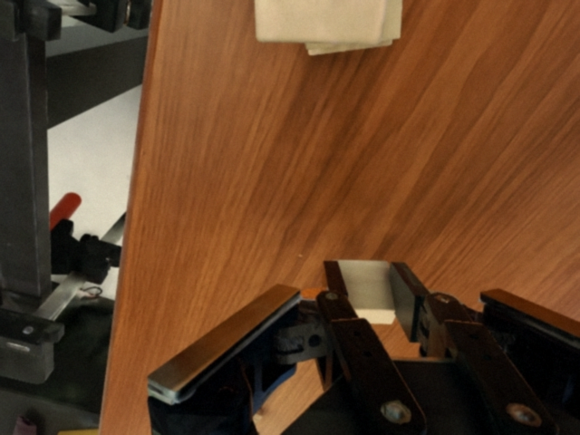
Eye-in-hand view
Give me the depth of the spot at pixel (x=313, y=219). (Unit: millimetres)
approximately 191 mm
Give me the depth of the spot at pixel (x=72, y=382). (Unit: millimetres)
approximately 1066 mm
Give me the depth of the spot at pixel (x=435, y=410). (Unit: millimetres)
approximately 76 mm
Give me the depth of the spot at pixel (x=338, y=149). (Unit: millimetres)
approximately 167 mm
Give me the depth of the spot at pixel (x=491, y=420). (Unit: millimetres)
approximately 67 mm
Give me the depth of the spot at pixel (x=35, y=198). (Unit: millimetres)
approximately 251 mm
